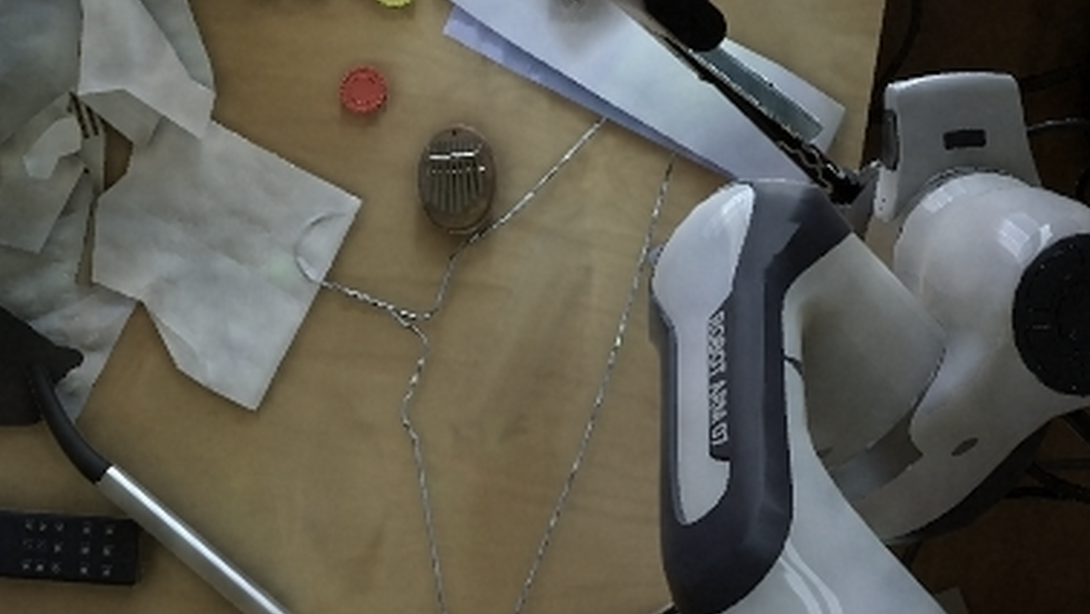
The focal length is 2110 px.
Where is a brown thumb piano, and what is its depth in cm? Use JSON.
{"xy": [462, 208], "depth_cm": 140.7}
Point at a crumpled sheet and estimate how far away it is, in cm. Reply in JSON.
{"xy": [24, 38], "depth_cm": 140.8}
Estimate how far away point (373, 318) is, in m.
1.428
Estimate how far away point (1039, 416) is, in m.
0.906
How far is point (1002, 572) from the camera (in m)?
2.083
